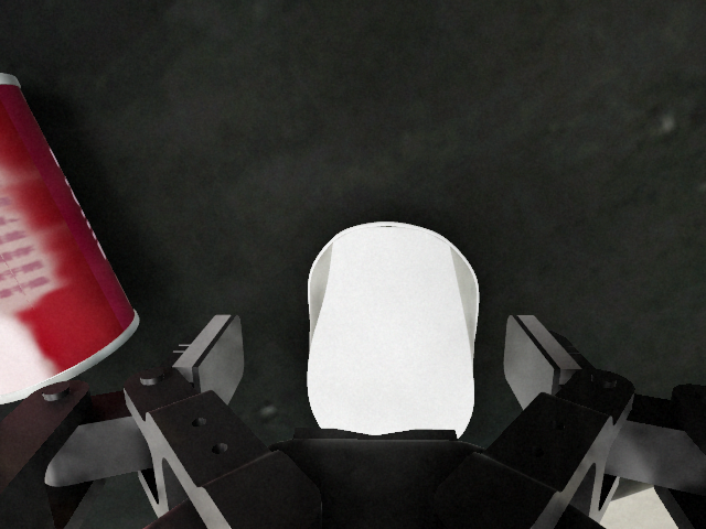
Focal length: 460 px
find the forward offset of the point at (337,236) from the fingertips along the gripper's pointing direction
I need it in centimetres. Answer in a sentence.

The approach depth from the fingertips to the point at (337,236) is about 1.0 cm.

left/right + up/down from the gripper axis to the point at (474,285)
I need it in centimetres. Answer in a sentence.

Lining up the fingers on the point at (474,285) means moving them 3.5 cm right and 1.4 cm up.

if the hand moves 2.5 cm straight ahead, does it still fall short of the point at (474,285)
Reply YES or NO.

NO.

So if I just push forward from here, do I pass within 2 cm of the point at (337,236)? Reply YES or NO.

NO.

